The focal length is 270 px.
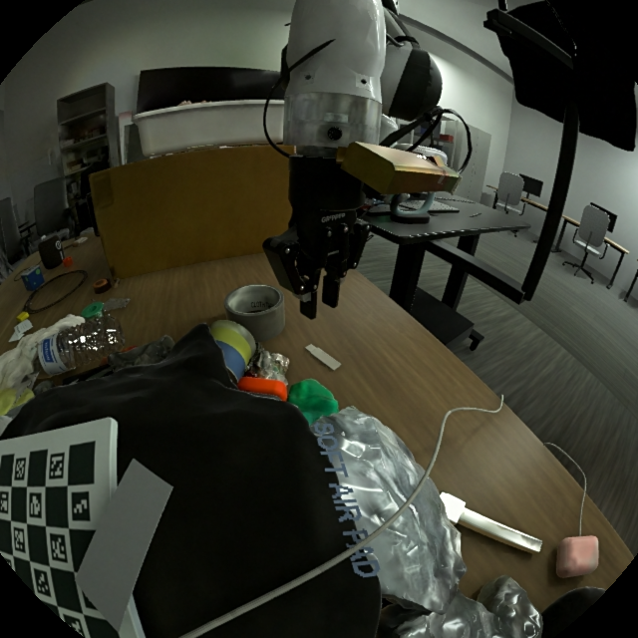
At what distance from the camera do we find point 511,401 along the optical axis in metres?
1.115

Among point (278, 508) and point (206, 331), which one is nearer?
point (278, 508)

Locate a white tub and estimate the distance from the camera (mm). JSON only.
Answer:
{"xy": [165, 123], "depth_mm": 381}

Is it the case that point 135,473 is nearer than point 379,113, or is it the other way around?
point 135,473

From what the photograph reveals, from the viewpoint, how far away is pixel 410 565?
102mm

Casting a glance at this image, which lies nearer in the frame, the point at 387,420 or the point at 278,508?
the point at 278,508

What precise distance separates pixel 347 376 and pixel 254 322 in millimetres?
141

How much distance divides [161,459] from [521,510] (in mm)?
323

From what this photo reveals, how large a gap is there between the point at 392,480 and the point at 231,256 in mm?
586

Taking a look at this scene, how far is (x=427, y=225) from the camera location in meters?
0.650

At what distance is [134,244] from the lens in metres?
0.494

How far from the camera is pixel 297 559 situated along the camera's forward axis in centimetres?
8.5

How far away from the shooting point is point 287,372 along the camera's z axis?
1.110 ft

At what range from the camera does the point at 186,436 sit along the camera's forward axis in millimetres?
130

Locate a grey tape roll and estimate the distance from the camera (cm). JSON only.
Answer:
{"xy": [270, 299], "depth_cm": 42.6}

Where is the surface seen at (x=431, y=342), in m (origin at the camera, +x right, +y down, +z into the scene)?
(0.173, 0.036, 0.397)

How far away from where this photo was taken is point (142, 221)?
1.558 feet

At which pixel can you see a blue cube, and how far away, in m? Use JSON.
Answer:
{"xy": [33, 274], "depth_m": 0.472}

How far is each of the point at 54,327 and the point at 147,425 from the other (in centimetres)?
34.3

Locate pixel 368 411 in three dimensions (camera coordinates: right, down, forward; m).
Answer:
(0.056, 0.105, 0.294)
